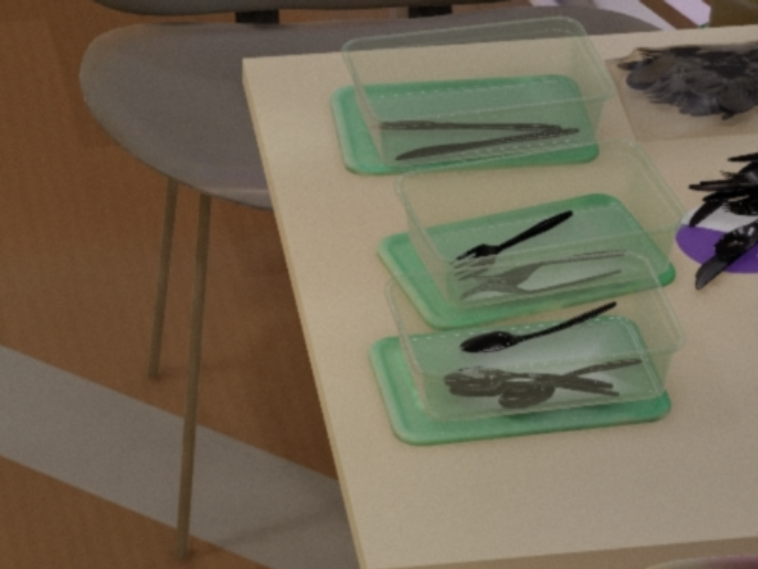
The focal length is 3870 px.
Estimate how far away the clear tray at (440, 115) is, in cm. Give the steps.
Real span: about 24.2 cm
Edges: (357, 105), (610, 75)
Span in the image = sqrt((610 - 357)^2 + (105 - 75)^2) = 255 px
Depth = focal length * real span / span in the image = 3870 * 24.2 / 255 = 367.3 cm
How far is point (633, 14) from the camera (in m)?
4.49
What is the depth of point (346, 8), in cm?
433.8
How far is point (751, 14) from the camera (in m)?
3.98
